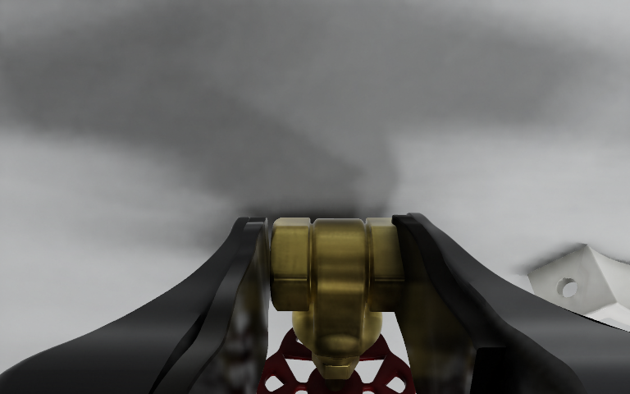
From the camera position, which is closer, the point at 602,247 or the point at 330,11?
the point at 330,11

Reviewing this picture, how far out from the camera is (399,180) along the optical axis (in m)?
0.115

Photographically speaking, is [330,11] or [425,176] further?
[425,176]

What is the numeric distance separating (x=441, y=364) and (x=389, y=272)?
0.093ft

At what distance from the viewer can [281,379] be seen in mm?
140

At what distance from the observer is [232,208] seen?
126 mm

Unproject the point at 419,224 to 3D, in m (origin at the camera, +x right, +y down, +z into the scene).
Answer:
(0.024, 0.006, 0.095)

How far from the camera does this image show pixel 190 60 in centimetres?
9.1

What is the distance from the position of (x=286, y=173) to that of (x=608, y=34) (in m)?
0.077

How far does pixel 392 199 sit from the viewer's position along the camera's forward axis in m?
0.121

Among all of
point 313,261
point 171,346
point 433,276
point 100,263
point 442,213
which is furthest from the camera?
point 100,263

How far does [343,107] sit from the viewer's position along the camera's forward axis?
0.099m

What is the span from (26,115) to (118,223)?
4.2 centimetres

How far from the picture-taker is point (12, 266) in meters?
0.152

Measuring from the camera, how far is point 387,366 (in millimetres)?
143

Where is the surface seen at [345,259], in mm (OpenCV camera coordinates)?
(7, 15, 99)
